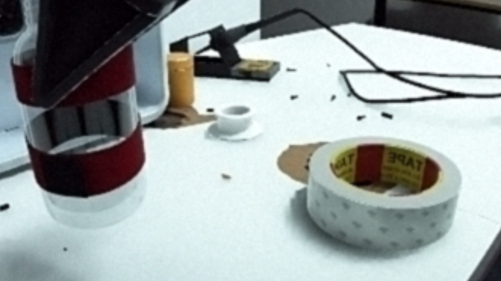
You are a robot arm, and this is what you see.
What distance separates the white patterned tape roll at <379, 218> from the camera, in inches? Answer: About 10.8 in.
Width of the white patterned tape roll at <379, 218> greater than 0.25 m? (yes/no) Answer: No.
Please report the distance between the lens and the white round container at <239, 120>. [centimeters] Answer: About 44.6 cm.
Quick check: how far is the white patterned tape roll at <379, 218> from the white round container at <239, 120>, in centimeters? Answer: About 20.8 cm.
